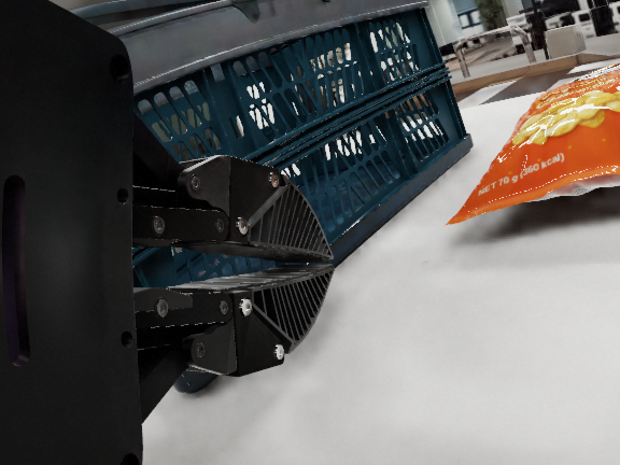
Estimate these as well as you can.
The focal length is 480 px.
Report the point-to-point distance between the dark blue crate at (178,58) and pixel (538,356). I need it in centimeters. Roughly is fine. Format: JSON Answer: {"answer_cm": 19}
Is the dark blue crate at (178,58) nearer than 50 centimeters to the camera or not? Format: JSON Answer: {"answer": true}
I'd like to know the distance between pixel (334,354) and pixel (450,451). I need it in centimeters. Roughly is fine. Format: JSON Answer: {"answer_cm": 8}
Can you tell if pixel (538,356) is more than 24 centimeters away from the camera? Format: JSON Answer: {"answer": false}
